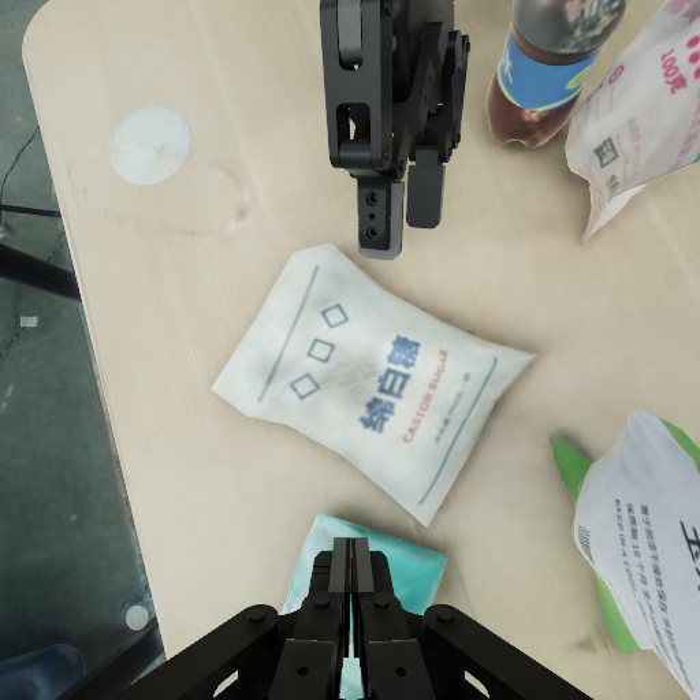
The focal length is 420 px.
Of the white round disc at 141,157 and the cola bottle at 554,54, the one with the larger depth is the white round disc.
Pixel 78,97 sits 39.3 cm from the camera.
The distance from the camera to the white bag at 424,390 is 28.1 cm.
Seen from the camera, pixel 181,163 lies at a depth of 36.8 cm.
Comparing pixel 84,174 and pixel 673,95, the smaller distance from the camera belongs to pixel 673,95.
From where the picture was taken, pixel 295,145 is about 35.7 cm away.
